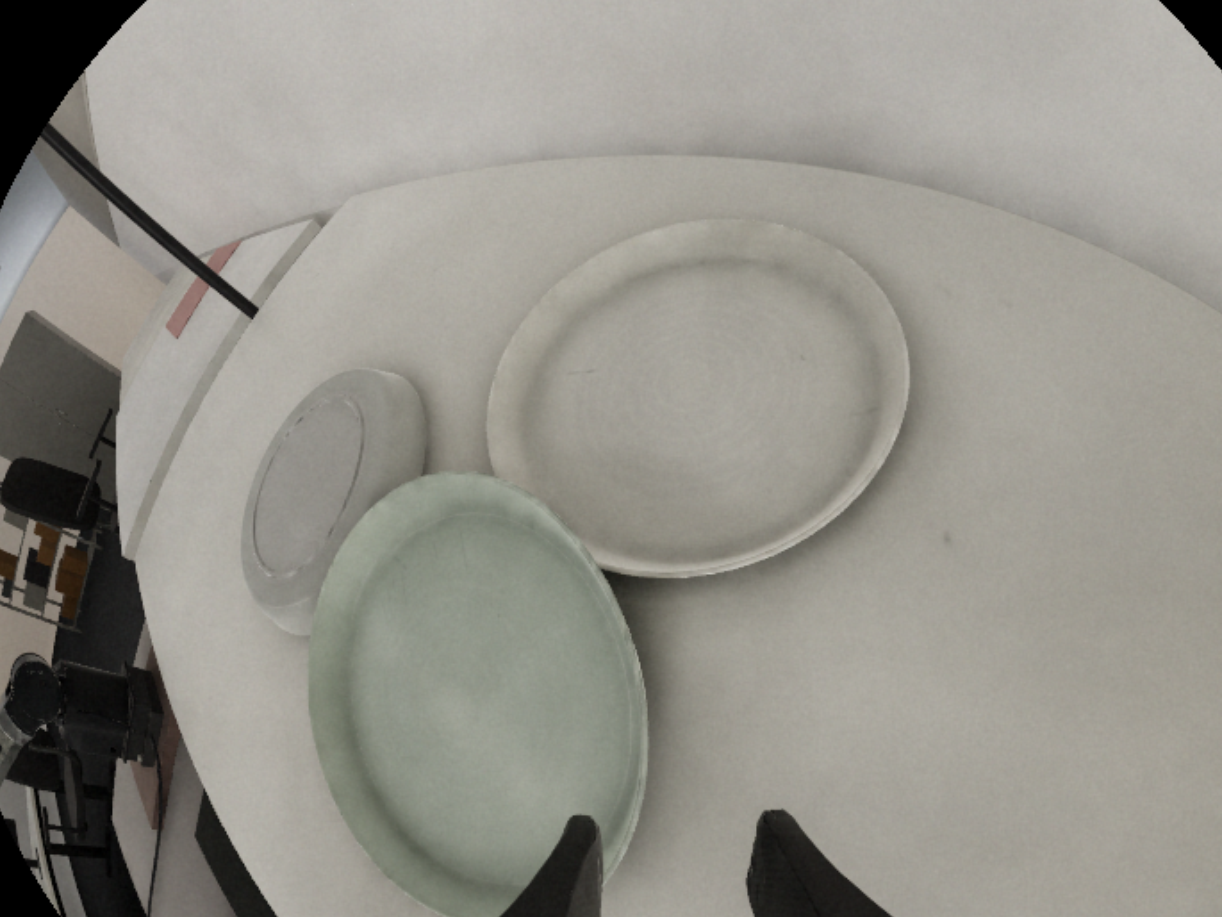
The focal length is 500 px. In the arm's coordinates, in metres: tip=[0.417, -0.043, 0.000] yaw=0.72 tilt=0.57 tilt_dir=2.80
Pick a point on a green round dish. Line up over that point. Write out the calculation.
Green round dish: pixel (420, 696)
Where the gripper would land: (731, 789)
Offset right in the image ≈ -0.130 m
Offset up in the image ≈ 0.029 m
Image right, in the arm's axes = (cos(yaw), sin(yaw)) = (cos(0.72), sin(0.72)) = (0.752, 0.659)
Image up, in the arm's axes = (-sin(yaw), cos(yaw)) = (-0.659, 0.752)
Move = offset right * image right + offset up * image up = -0.130 * (0.752, 0.659) + 0.029 * (-0.659, 0.752) = (-0.117, -0.064) m
Goal = tip + move = (0.417, -0.043) + (-0.117, -0.064) = (0.300, -0.107) m
Length of the move = sqrt((-0.117)^2 + (-0.064)^2) = 0.133 m
Already lined up (within 0.02 m)? 0.133 >= 0.02, so no
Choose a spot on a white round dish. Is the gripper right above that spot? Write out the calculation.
White round dish: pixel (698, 462)
Where the gripper would land: (731, 789)
Offset right in the image ≈ -0.009 m
Offset up in the image ≈ 0.126 m
Image right, in the arm's axes = (cos(yaw), sin(yaw)) = (cos(0.72), sin(0.72)) = (0.752, 0.659)
Image up, in the arm's axes = (-sin(yaw), cos(yaw)) = (-0.659, 0.752)
Move = offset right * image right + offset up * image up = -0.009 * (0.752, 0.659) + 0.126 * (-0.659, 0.752) = (-0.090, 0.089) m
Goal = tip + move = (0.417, -0.043) + (-0.090, 0.089) = (0.327, 0.046) m
Length of the move = sqrt((-0.090)^2 + 0.089^2) = 0.127 m
Lined up (within 0.02 m)? 0.127 >= 0.02, so no
